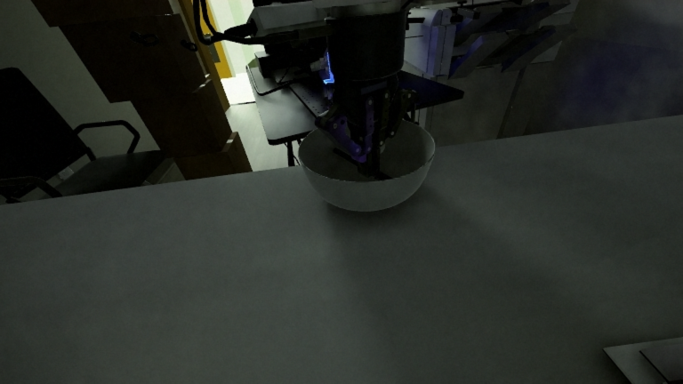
How much distance separates the camera from the spot at pixel 115,159 in millimetres? Number only.
1301

Range to the spot at pixel 488,143 in millimetres? Number only.
410

Estimate the camera's range to the spot at pixel 151,94. [millimetres] Number only.
1257

From the camera's point of view, is the spot at pixel 487,339 more than 250 mm away?
no

Would the spot at pixel 53,165 be more than 600 mm from the camera in this shot?
yes

Say the depth of the spot at pixel 495,122. [millimetres] Number only.
1310

